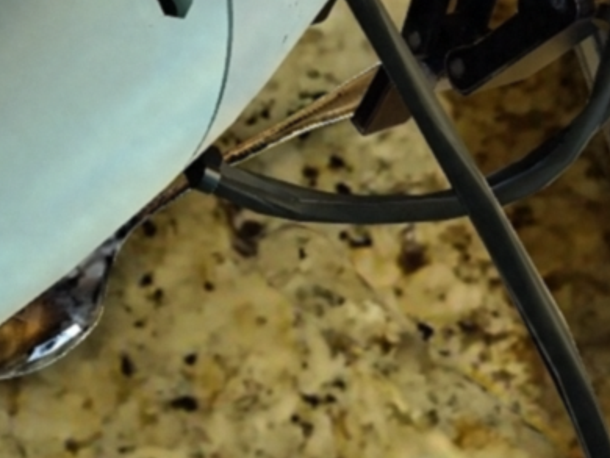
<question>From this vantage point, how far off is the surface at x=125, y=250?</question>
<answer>The surface at x=125, y=250 sits about 0.800 metres away.</answer>
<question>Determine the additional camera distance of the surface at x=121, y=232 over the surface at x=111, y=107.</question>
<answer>Close to 0.484 metres.</answer>
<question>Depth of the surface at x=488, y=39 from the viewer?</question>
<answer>Depth: 0.695 metres.</answer>
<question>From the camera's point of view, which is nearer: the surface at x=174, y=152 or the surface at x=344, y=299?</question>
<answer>That would be the surface at x=174, y=152.</answer>
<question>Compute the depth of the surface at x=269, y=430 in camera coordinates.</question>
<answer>It's 0.771 metres away.</answer>
